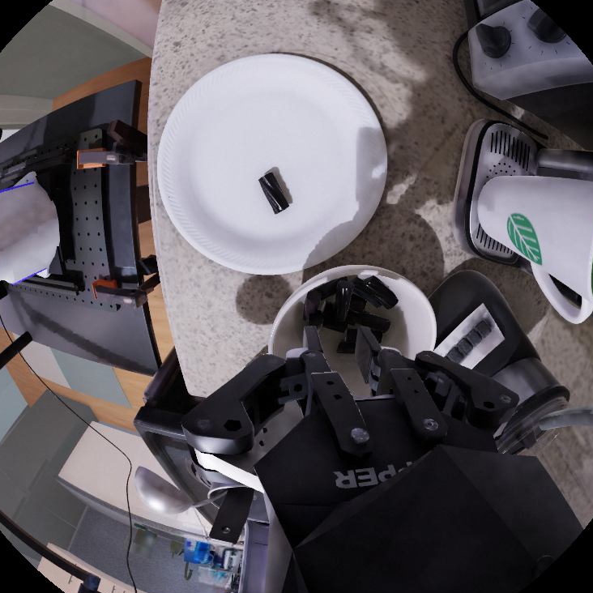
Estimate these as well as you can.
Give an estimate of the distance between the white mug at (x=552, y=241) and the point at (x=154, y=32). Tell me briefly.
Just about 103.7 centimetres.

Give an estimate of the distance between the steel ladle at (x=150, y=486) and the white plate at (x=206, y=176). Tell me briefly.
Just about 28.5 centimetres.

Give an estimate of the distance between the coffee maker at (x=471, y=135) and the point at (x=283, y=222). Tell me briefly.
Just about 22.9 centimetres.

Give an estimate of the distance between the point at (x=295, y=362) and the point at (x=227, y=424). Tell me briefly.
Just about 5.7 centimetres.

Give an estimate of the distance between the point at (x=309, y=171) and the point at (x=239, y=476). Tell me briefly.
Just about 24.1 centimetres.

